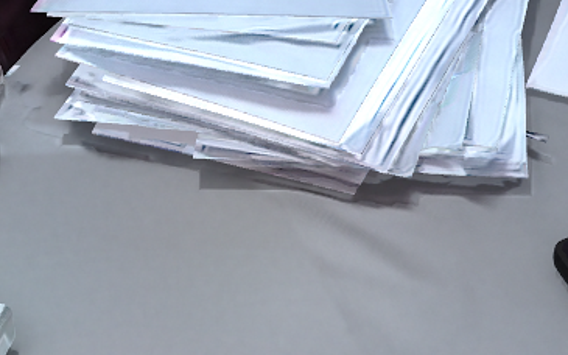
- Looking at this photo, what's the depth of the spot at pixel <150, 119> (mm)? Answer in JSON.
- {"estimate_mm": 732}
- From where this photo was taken, how far away is the spot at pixel <35, 35> (mm)? Answer in JSON.
- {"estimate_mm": 810}
- How far off is the spot at pixel <445, 36> from whoever took this picture (mm)? Answer in JSON.
- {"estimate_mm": 771}
